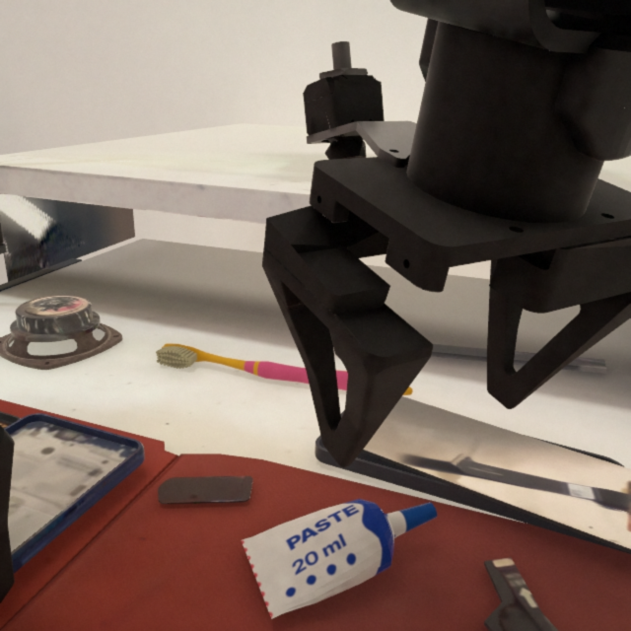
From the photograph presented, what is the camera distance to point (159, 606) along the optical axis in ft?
0.774

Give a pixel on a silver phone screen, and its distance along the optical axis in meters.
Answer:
(400,440), 0.330 meters

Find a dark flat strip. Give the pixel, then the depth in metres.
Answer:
(242, 492), 0.297 metres

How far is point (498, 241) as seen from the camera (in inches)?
6.30

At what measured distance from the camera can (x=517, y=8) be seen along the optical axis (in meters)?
0.136

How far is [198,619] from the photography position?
0.758 ft

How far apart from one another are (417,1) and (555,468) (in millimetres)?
236

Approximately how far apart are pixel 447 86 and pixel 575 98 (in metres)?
0.034

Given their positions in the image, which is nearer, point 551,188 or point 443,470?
point 551,188

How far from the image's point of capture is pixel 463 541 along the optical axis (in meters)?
0.274

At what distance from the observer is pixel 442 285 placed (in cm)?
15.8

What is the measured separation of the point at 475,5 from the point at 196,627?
22.1 cm

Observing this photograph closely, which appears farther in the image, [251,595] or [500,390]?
[500,390]

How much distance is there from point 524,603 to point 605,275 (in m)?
0.131

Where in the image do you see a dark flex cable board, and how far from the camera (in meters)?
(517, 595), 0.242 meters

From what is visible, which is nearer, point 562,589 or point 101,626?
point 101,626

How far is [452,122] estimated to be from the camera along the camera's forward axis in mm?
170

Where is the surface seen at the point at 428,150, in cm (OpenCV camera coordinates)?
(3.3, -4.8, 18.0)

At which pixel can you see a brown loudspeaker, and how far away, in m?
[67, 312], 0.440 m

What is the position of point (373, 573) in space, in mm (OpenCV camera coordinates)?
(22, 101, 241)

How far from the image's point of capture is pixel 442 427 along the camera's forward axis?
1.131 feet
